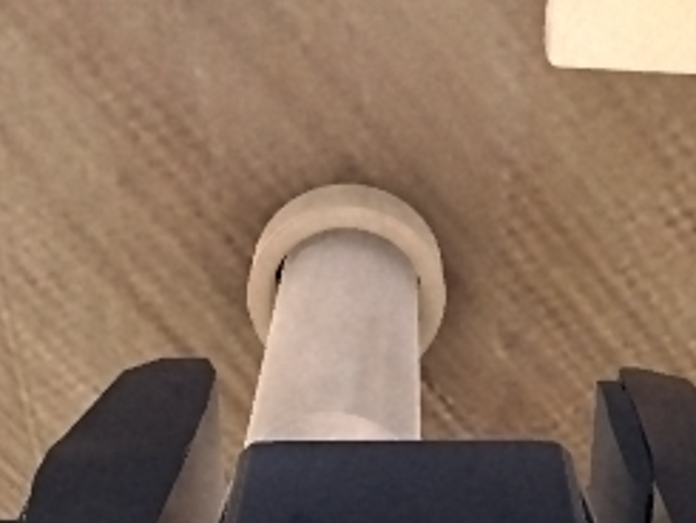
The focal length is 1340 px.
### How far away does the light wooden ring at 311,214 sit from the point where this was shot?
0.274 m

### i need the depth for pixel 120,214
0.292 m

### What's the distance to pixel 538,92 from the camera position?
0.280 m

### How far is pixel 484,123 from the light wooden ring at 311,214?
0.042 m

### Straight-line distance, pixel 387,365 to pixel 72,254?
0.097 m

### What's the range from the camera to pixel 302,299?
0.251 m

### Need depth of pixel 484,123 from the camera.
0.283 m

